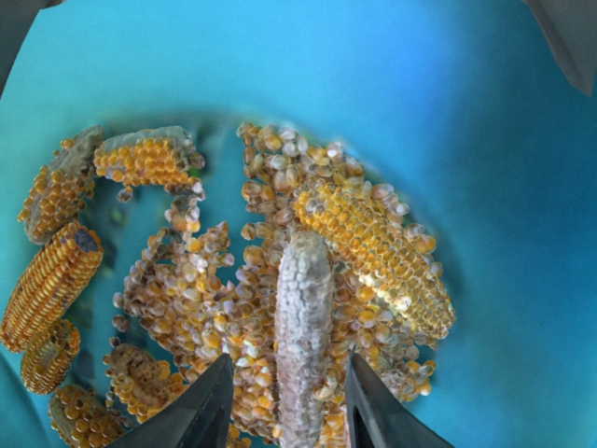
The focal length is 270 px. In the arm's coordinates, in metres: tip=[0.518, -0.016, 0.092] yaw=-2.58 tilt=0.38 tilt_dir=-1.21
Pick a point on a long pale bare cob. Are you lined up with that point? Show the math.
Long pale bare cob: pixel (303, 315)
Spot straight below the gripper: (287, 337)
Error right in the picture ≈ 0.007 m
Error up in the picture ≈ 0.012 m
Picture right, in the arm's axes = (cos(yaw), sin(yaw)) = (cos(-2.58), sin(-2.58)) = (-0.846, -0.533)
Picture up, in the arm's axes = (-sin(yaw), cos(yaw)) = (0.533, -0.846)
Move = error right · picture right + error up · picture up = 0.007 · (-0.846, -0.533) + 0.012 · (0.533, -0.846) = (0.000, -0.014) m
New position = tip + move = (0.518, -0.016) + (0.000, -0.014) = (0.518, -0.030) m
Distance to move = √(0.000² + (-0.014)²) = 0.014 m
Lined up (within 0.02 m)? 0.014 < 0.02, so yes
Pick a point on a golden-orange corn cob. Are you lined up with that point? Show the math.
Golden-orange corn cob: pixel (61, 257)
Spot straight below the gripper: (287, 337)
Error right in the picture ≈ -0.130 m
Error up in the picture ≈ 0.030 m
Picture right, in the arm's axes = (cos(yaw), sin(yaw)) = (cos(-2.58), sin(-2.58)) = (-0.846, -0.533)
Picture up, in the arm's axes = (-sin(yaw), cos(yaw)) = (0.533, -0.846)
Move = error right · picture right + error up · picture up = -0.130 · (-0.846, -0.533) + 0.030 · (0.533, -0.846) = (0.126, 0.044) m
New position = tip + move = (0.518, -0.016) + (0.126, 0.044) = (0.644, 0.028) m
Distance to move = √(0.126² + 0.044²) = 0.133 m
Lined up (within 0.02 m)? 0.133 ≥ 0.02, so no
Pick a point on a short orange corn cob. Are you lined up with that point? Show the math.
Short orange corn cob: pixel (118, 159)
Spot straight below the gripper: (287, 337)
Error right in the picture ≈ -0.088 m
Error up in the picture ≈ 0.083 m
Picture right, in the arm's axes = (cos(yaw), sin(yaw)) = (cos(-2.58), sin(-2.58)) = (-0.846, -0.533)
Picture up, in the arm's axes = (-sin(yaw), cos(yaw)) = (0.533, -0.846)
Move = error right · picture right + error up · picture up = -0.088 · (-0.846, -0.533) + 0.083 · (0.533, -0.846) = (0.119, -0.023) m
New position = tip + move = (0.518, -0.016) + (0.119, -0.023) = (0.637, -0.039) m
Distance to move = √(0.119² + (-0.023)²) = 0.121 m
Lined up (within 0.02 m)? 0.121 ≥ 0.02, so no
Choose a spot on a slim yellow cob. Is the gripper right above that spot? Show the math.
Slim yellow cob: pixel (350, 216)
Spot straight below the gripper: (287, 337)
Error right in the picture ≈ 0.025 m
Error up in the picture ≈ 0.055 m
Picture right, in the arm's axes = (cos(yaw), sin(yaw)) = (cos(-2.58), sin(-2.58)) = (-0.846, -0.533)
Picture up, in the arm's axes = (-sin(yaw), cos(yaw)) = (0.533, -0.846)
Move = error right · picture right + error up · picture up = 0.025 · (-0.846, -0.533) + 0.055 · (0.533, -0.846) = (0.008, -0.060) m
New position = tip + move = (0.518, -0.016) + (0.008, -0.060) = (0.526, -0.076) m
Distance to move = √(0.008² + (-0.060)²) = 0.061 m
Lined up (within 0.02 m)? 0.061 ≥ 0.02, so no
